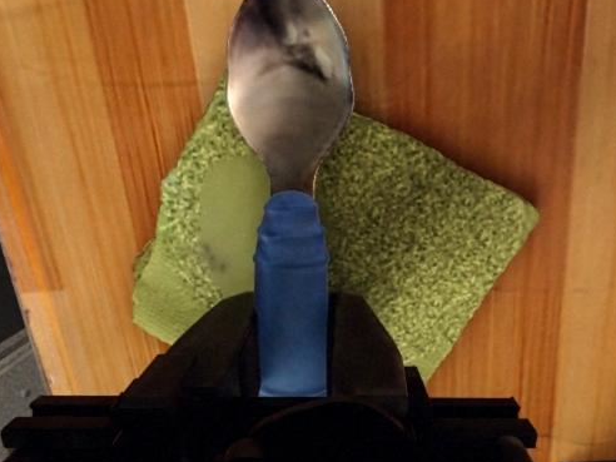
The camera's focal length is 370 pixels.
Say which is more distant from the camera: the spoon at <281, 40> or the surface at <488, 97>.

the surface at <488, 97>

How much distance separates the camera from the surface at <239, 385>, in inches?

around 3.3 in

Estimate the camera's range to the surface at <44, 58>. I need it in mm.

around 122 mm

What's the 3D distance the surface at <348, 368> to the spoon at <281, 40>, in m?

around 0.078 m

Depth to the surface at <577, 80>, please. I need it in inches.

around 4.3 in

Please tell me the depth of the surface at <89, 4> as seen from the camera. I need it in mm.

around 116 mm

